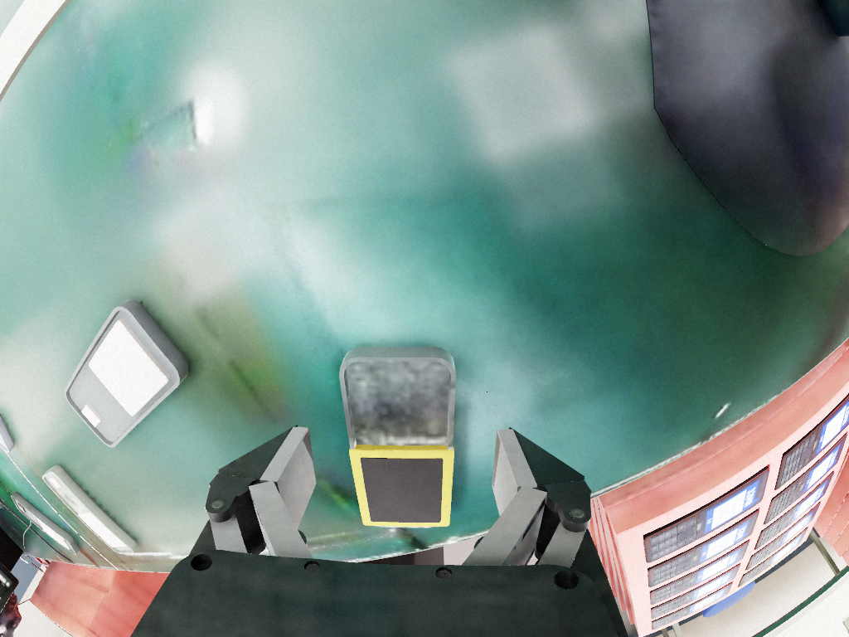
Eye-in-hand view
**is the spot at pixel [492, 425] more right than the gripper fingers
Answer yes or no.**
yes

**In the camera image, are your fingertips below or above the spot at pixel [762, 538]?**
above

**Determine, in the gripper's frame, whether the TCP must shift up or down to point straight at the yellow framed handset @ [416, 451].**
down

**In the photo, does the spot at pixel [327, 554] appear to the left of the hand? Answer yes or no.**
yes

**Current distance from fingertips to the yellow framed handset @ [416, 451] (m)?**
0.021

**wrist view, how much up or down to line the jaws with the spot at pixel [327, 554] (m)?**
down: 0.130

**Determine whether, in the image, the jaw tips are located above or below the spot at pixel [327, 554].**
above

